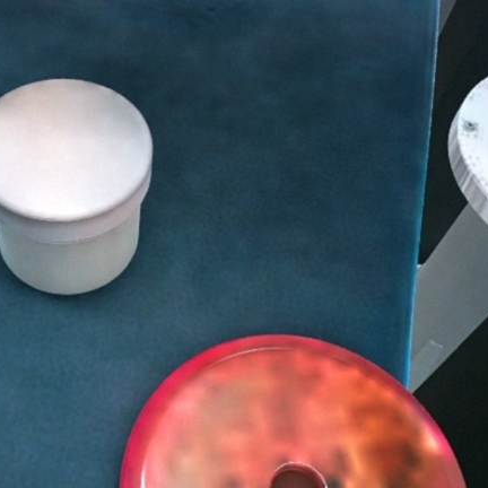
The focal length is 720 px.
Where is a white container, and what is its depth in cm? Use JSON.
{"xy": [44, 151], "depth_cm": 20.4}
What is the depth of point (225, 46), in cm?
30.3
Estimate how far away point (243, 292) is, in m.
0.240
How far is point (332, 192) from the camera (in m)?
0.264
